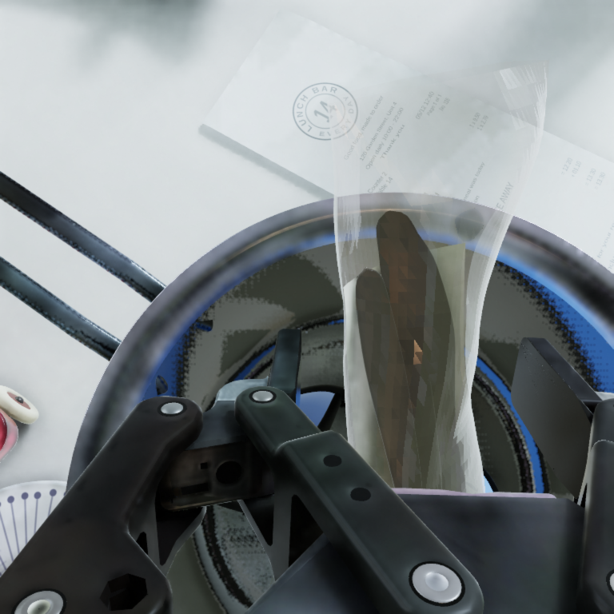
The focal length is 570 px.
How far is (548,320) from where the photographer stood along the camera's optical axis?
0.613ft

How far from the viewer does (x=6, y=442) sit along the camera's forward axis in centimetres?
21.4

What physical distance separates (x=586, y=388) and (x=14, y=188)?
162 mm

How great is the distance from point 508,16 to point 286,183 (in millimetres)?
154

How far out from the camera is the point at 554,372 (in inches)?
5.53

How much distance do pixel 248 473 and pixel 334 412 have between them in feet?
0.364

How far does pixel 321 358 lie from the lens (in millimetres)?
256

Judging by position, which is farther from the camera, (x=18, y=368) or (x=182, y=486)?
(x=18, y=368)

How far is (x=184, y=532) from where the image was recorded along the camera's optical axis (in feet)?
0.378

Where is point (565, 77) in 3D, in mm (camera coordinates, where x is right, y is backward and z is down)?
(135, -297, -120)

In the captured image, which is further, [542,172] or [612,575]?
[542,172]

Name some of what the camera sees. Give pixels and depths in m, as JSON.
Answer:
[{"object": "translucent packet", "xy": [402, 153], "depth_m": 0.118}]

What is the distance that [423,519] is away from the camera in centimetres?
9.1

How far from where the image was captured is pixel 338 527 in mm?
81

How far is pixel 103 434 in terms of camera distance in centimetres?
15.0

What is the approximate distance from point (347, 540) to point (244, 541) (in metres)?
0.174

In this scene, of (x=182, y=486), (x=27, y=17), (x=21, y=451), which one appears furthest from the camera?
(x=27, y=17)

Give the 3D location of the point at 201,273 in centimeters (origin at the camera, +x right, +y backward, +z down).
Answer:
(-3.0, -15.9, -1.0)
